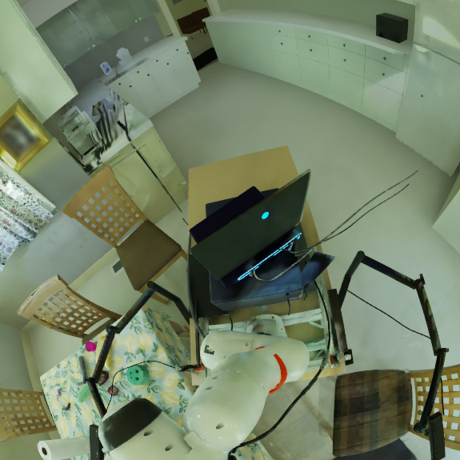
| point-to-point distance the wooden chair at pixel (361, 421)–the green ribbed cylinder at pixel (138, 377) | 107.2 cm |
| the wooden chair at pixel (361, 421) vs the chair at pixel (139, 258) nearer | The wooden chair |
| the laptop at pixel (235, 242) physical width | 36.9 cm |
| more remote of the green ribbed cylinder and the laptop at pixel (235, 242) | The green ribbed cylinder |
